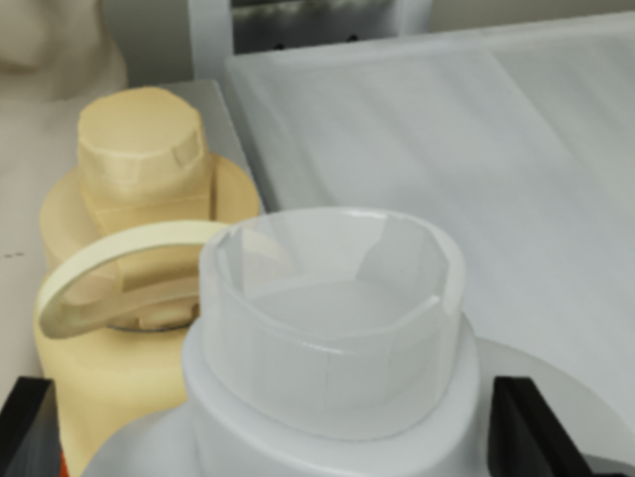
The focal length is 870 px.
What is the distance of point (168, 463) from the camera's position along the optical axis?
19.6 centimetres

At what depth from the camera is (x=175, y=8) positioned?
924mm

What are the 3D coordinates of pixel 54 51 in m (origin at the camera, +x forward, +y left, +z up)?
(0.297, 0.091, 0.065)

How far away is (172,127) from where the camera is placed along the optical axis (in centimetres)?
26.1

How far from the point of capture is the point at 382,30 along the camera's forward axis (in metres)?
1.017

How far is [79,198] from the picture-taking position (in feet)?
0.890

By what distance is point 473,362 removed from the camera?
0.165 meters

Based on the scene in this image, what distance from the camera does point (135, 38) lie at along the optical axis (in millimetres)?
931

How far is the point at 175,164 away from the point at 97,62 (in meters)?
0.088

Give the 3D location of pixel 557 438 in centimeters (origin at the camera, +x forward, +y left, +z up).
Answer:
(14.8, -4.0, -3.4)

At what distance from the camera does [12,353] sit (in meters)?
0.311

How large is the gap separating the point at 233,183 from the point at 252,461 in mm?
139

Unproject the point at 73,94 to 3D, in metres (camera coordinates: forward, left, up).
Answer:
(0.325, 0.093, 0.055)

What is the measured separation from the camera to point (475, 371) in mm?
163
